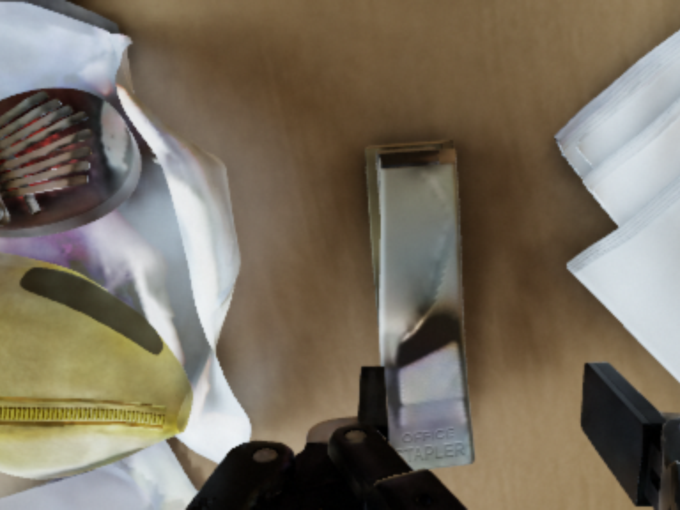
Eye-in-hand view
- the grey stapler at 434,424 from gripper fingertips: 56 millimeters.
- the wooden kalimba fingertip range: 188 millimeters.
- pre-approach gripper alignment for point 611,261: 64 millimeters right, then 26 millimeters up.
- finger-to-yellow banana-shaped pouch gap: 153 millimeters.
